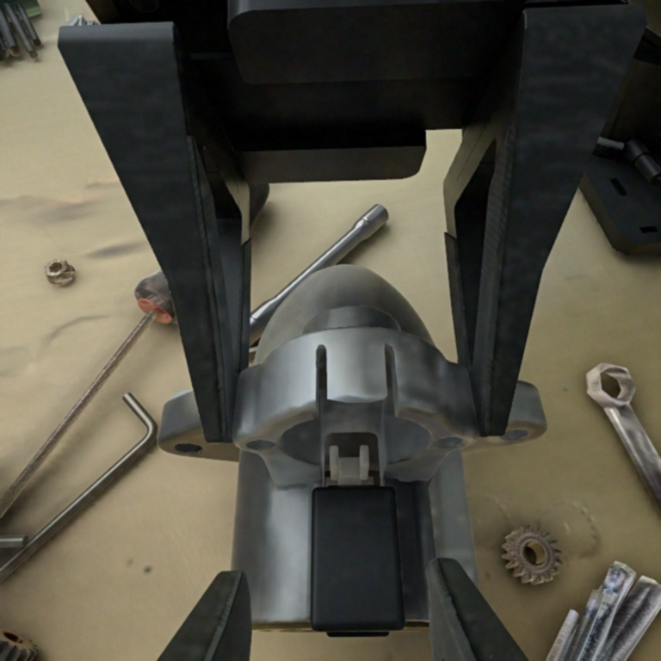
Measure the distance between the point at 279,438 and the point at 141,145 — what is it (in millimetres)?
61

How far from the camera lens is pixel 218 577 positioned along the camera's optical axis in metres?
0.09

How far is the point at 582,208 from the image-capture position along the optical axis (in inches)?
12.11

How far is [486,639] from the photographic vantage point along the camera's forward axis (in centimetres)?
6.8

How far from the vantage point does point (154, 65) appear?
8.5cm

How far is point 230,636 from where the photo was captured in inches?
2.98

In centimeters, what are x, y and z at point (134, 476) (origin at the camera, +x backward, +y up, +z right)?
(-22.5, -6.6, -8.9)

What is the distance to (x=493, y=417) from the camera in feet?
0.33

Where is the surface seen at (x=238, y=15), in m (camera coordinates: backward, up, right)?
(-0.085, 0.054, -0.016)

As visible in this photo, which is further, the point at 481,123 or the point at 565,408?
the point at 565,408

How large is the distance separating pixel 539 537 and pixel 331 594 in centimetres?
12.4

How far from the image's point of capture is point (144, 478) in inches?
8.84

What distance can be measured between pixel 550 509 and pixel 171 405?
6.50 inches

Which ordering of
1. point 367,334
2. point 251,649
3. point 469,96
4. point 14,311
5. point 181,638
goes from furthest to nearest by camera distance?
point 14,311 > point 251,649 > point 469,96 > point 367,334 > point 181,638

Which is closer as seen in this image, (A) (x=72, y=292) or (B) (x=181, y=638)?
(B) (x=181, y=638)

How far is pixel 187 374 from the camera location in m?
0.25

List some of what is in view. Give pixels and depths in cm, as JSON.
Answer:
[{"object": "screwdriver", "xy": [156, 287], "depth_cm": 24.7}, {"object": "small gear", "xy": [520, 544], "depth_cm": 19.7}, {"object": "hex key", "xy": [70, 509], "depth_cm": 21.3}, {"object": "silver combination wrench", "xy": [633, 435], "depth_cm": 22.5}]

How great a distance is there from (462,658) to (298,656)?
0.489ft
